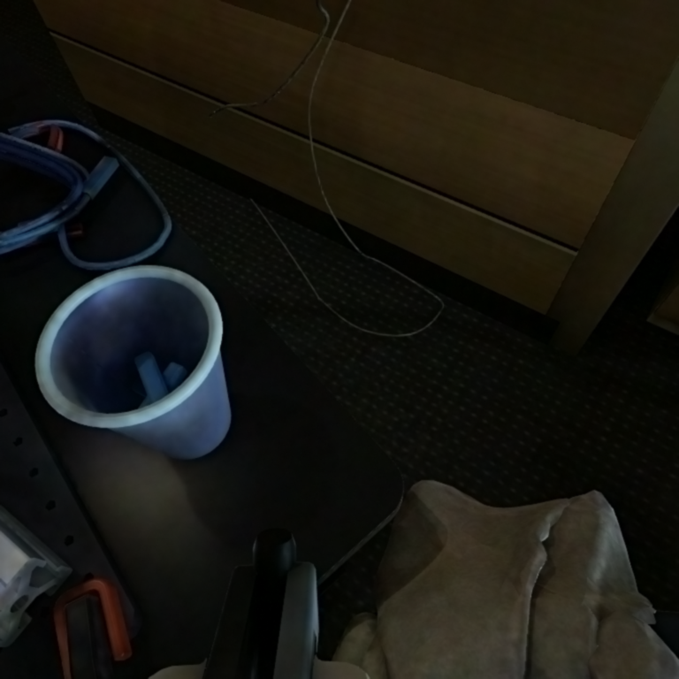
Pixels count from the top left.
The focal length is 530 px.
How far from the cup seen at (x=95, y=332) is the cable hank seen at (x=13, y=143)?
Roughly 240 millimetres
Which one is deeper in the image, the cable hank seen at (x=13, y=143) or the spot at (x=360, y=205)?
The spot at (x=360, y=205)
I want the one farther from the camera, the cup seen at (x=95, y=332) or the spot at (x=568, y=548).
The spot at (x=568, y=548)
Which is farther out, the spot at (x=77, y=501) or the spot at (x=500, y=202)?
The spot at (x=500, y=202)
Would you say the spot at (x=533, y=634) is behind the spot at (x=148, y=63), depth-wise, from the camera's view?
No
